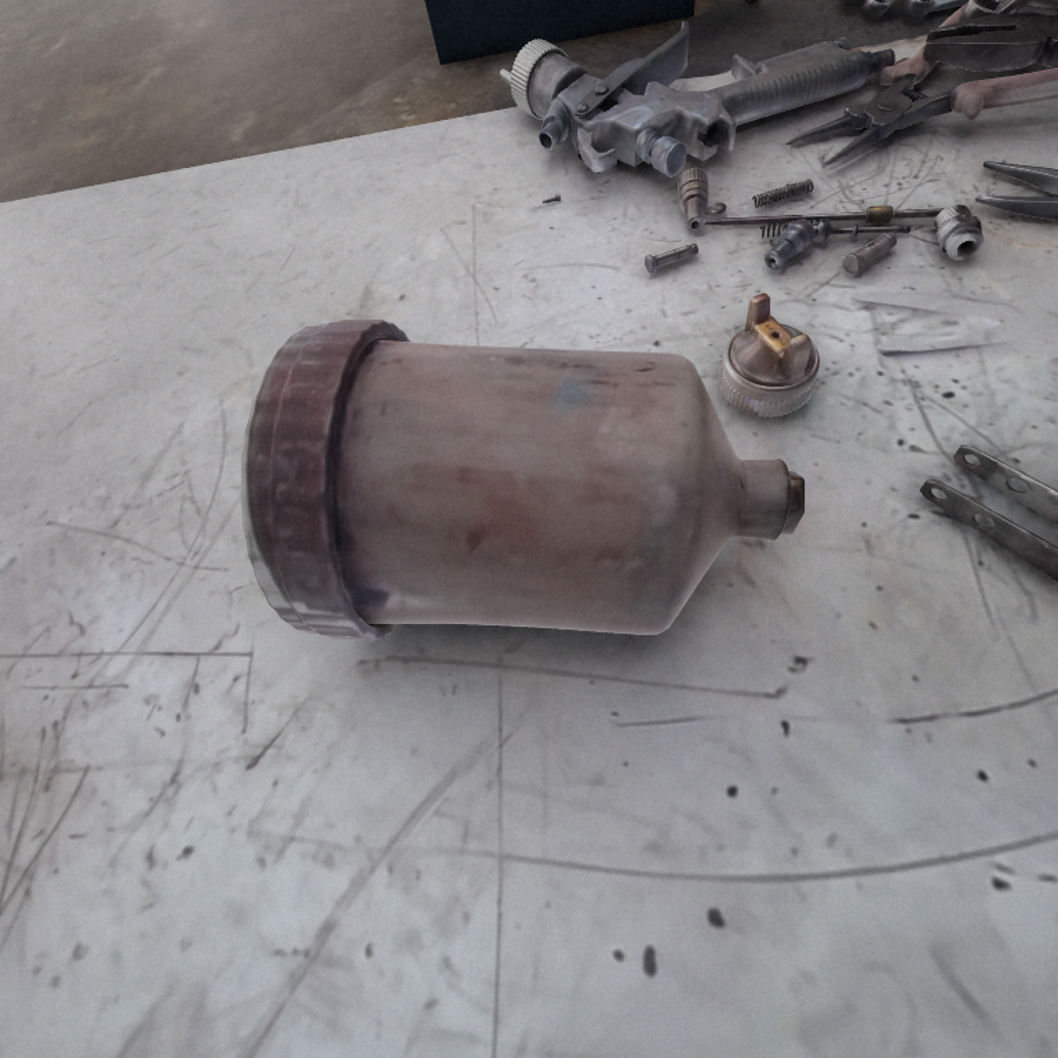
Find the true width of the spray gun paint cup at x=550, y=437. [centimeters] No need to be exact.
Around 8 cm
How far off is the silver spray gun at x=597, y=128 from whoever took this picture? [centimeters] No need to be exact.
Around 32 cm
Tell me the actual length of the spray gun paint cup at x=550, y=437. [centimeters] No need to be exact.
Around 13 cm
